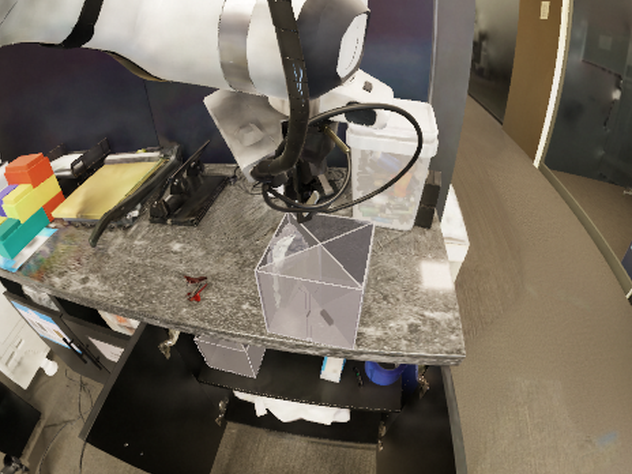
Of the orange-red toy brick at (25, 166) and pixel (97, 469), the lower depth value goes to the orange-red toy brick at (25, 166).
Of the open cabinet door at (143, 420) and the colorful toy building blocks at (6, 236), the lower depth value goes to the open cabinet door.
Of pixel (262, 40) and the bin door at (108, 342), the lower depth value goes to pixel (262, 40).
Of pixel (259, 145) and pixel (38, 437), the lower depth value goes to pixel (259, 145).
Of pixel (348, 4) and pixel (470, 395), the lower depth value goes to pixel (348, 4).
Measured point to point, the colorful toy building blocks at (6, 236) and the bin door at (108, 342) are 46.6 cm apart.
